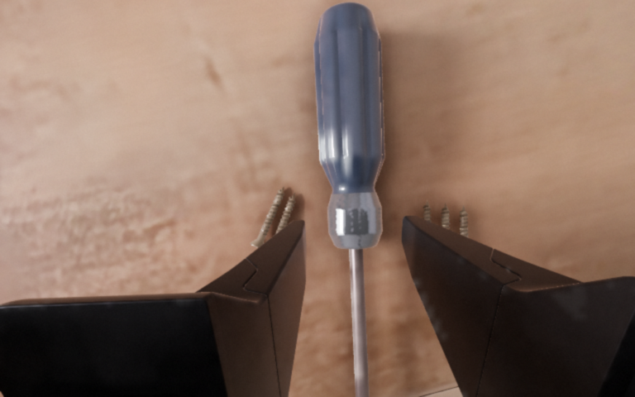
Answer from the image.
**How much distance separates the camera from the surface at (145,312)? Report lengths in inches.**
1.4 inches.

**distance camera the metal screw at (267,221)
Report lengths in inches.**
5.5 inches.

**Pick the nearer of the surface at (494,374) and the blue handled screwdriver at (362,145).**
The surface at (494,374).

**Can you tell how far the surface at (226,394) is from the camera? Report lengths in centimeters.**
4.1 centimeters.

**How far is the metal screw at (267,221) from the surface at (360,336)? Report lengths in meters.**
0.062 meters.

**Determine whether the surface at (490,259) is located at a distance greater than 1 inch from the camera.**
Yep.

